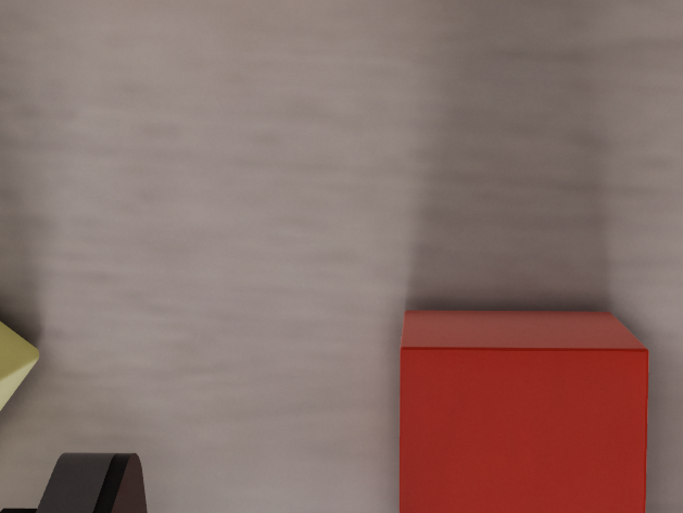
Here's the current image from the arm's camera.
Does the red cube seen at (518, 512) appear closer to the camera than the point at (285, 114) in this picture? True or false? -> True.
Checking: how far is the point at (394, 219) from my camera right now, in mm? -> 173 millimetres.
what is distance between the point at (379, 373) and the red cube seen at (518, 512)
I need it in mm. -> 37 millimetres.
For the log: distance between the point at (285, 114) and the point at (585, 174), in mm? -> 44 millimetres.
What's the distance between the point at (90, 119) and the point at (534, 142), in mm? -> 64 millimetres.
From where this photo was taken, how far away is the point at (90, 119), in mm? -> 175 millimetres.
